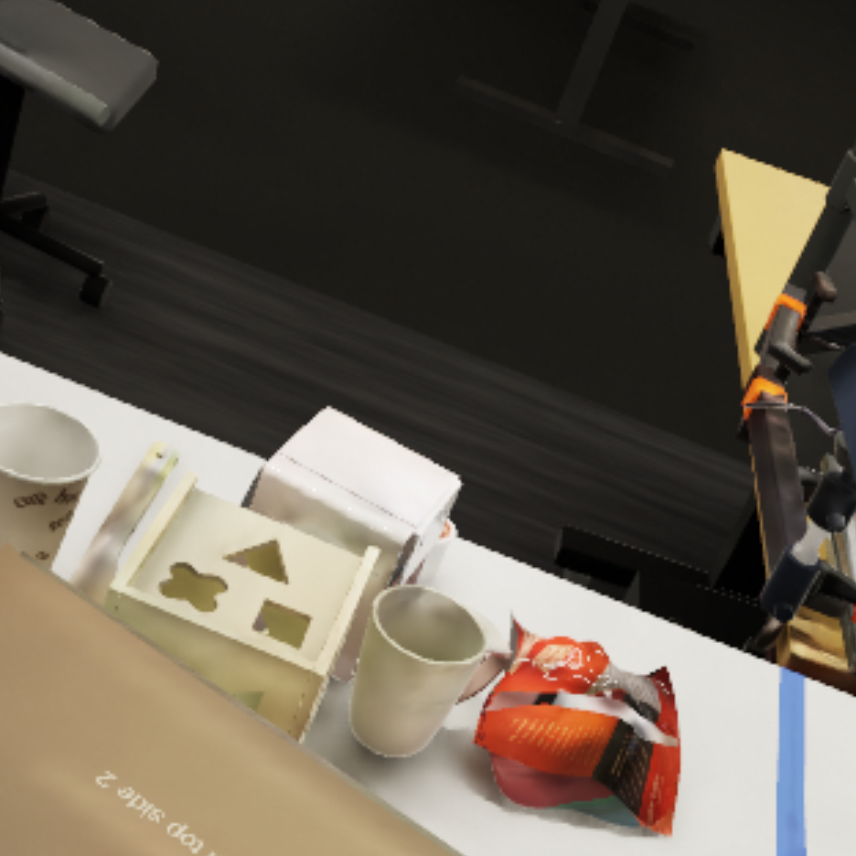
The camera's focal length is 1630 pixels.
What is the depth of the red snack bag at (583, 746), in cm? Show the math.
Actual span ≈ 10.9 cm
Edges: (565, 809), (610, 661)
Span in the image = √((610 − 565)² + (809 − 661)²) = 155 px
Distance from the camera = focal length × actual span / span in the image = 1630 × 10.9 / 155 = 114.6 cm
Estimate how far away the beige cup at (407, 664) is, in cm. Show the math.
Actual span ≈ 11.6 cm
Edges: (348, 721), (469, 606)
Span in the image = √((469 − 348)² + (721 − 606)²) = 167 px
Distance from the camera = focal length × actual span / span in the image = 1630 × 11.6 / 167 = 113.2 cm
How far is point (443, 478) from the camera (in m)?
1.20
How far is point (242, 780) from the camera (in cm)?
88.0
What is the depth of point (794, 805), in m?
1.25
